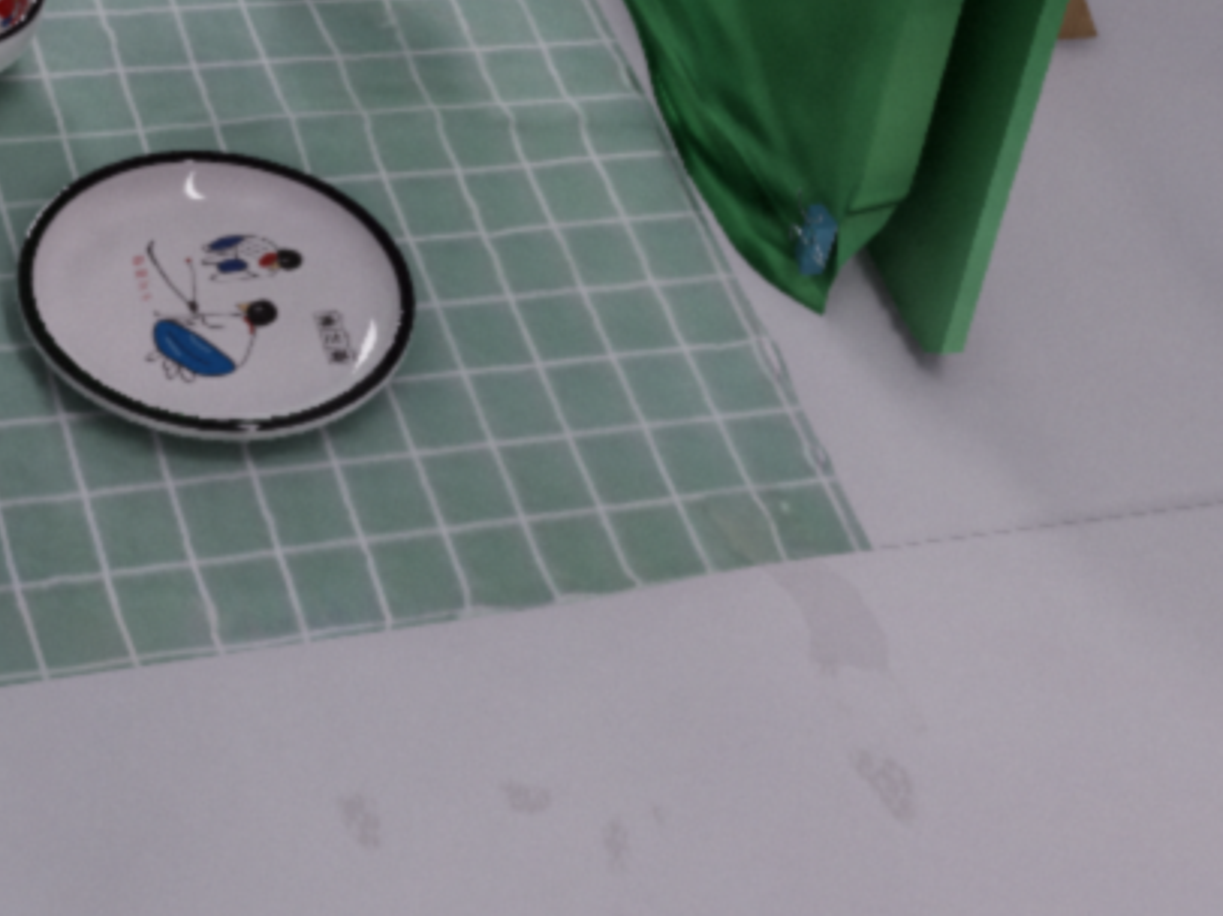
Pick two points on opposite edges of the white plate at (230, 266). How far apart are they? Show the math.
Real size ~ 18.6 cm
Edge pixels: (18, 295), (414, 295)
Apparent size = 414 - 18 = 396 px
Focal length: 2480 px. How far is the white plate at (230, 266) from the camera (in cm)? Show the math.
Depth = focal length * real size / apparent size = 2480 * 18.6 / 396 = 116.5 cm
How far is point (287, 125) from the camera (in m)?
1.283
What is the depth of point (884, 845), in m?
1.079
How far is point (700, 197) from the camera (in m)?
1.317
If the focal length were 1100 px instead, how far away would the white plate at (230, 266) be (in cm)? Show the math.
Depth = focal length * real size / apparent size = 1100 * 18.6 / 396 = 51.7 cm
